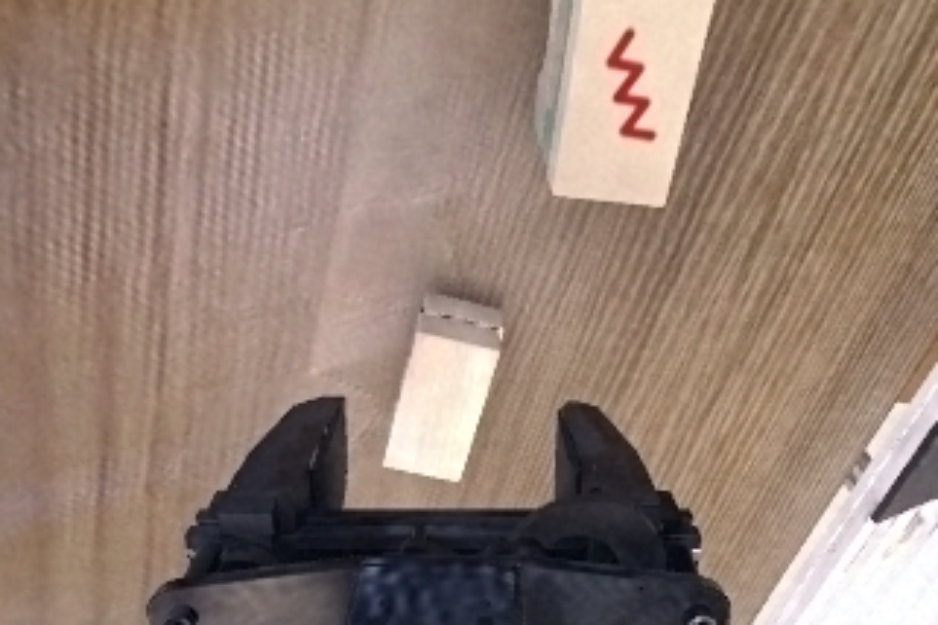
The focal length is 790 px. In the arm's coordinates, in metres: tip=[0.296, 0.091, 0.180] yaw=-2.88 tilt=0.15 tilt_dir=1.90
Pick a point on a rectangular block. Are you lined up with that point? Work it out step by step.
Rectangular block: at (448, 372)
Spot straight below the gripper: (455, 265)
Error right in the picture ~ -0.003 m
Error up in the picture ~ -0.027 m
Picture right, in the arm's axes = (cos(yaw), sin(yaw)) = (cos(-2.88), sin(-2.88)) = (-0.966, -0.259)
Picture up, in the arm's axes = (-sin(yaw), cos(yaw)) = (0.259, -0.966)
Move = error right * picture right + error up * picture up = -0.003 * (-0.966, -0.259) + (-0.027) * (0.259, -0.966) = (-0.004, 0.027) m
Goal = tip + move = (0.296, 0.091) + (-0.004, 0.027) = (0.292, 0.118) m
Distance to move = sqrt((-0.004)**2 + 0.027**2) = 0.027 m
Lined up (within 0.02 m)? 0.027 >= 0.02, so no
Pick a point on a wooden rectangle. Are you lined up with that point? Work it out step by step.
Wooden rectangle: at (620, 1)
Spot straight below the gripper: (455, 265)
Error right in the picture ~ 0.038 m
Error up in the picture ~ 0.098 m
Picture right, in the arm's axes = (cos(yaw), sin(yaw)) = (cos(-2.88), sin(-2.88)) = (-0.966, -0.259)
Picture up, in the arm's axes = (-sin(yaw), cos(yaw)) = (0.259, -0.966)
Move = error right * picture right + error up * picture up = 0.038 * (-0.966, -0.259) + 0.098 * (0.259, -0.966) = (-0.011, -0.105) m
Goal = tip + move = (0.296, 0.091) + (-0.011, -0.105) = (0.285, -0.014) m
Distance to move = sqrt((-0.011)**2 + (-0.105)**2) = 0.106 m
Lined up (within 0.02 m)? 0.106 >= 0.02, so no
